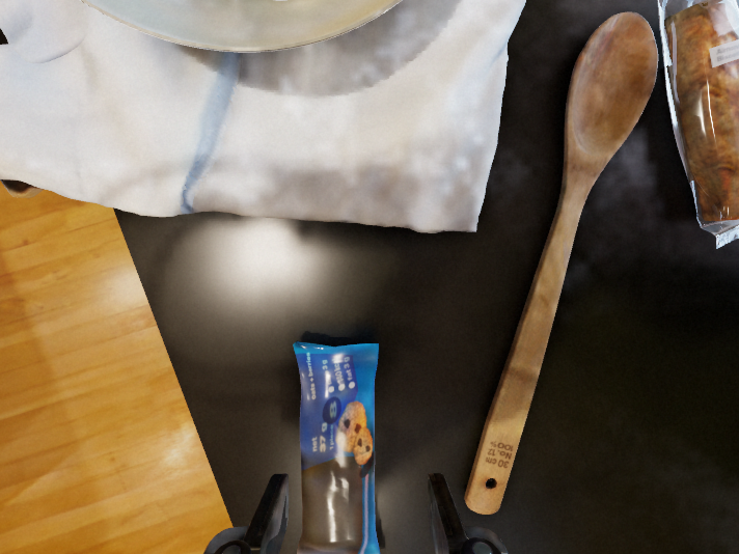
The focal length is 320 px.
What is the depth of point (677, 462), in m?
0.210
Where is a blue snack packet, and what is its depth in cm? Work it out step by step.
Position in the image: (334, 470)
Edges: (301, 456), (374, 455)
Size in the image = sqrt((374 - 301)^2 + (456 - 455)^2) = 73 px
Real size: about 4.2 cm
Distance from the camera = focal length * real size / size in the image = 320 * 4.2 / 73 = 18.4 cm
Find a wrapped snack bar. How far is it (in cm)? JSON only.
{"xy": [701, 66], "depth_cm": 17.1}
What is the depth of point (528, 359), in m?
0.189
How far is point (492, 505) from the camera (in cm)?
19.4
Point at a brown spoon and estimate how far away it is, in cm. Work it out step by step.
Position in the image: (612, 48)
Edges: (476, 451), (637, 13)
Size in the image = sqrt((637 - 476)^2 + (451 - 13)^2) = 467 px
Real size: about 27.0 cm
Distance from the camera = focal length * real size / size in the image = 320 * 27.0 / 467 = 18.5 cm
